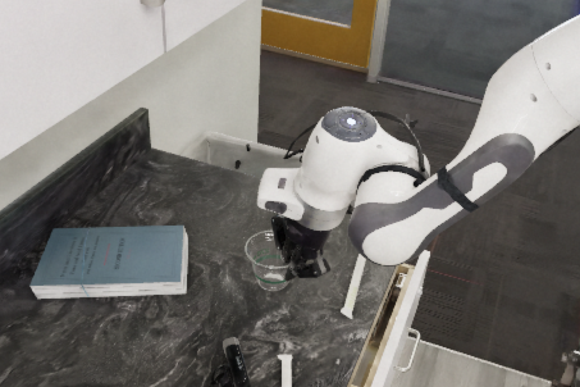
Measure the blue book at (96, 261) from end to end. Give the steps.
Actual span ≈ 24.1 cm
Endpoints: (38, 263), (188, 258)
Span in pixels = √((188 - 38)² + (263 - 258)²) = 150 px
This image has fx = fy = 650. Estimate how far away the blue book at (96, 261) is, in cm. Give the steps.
Depth = focal length × actual span / span in pixels = 650 × 24.1 / 150 = 104.4 cm
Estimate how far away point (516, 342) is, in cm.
226.8
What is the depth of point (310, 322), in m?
1.073
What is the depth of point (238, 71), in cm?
183.5
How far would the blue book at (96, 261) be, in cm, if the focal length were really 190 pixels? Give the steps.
Depth = focal length × actual span / span in pixels = 190 × 24.1 / 150 = 30.5 cm
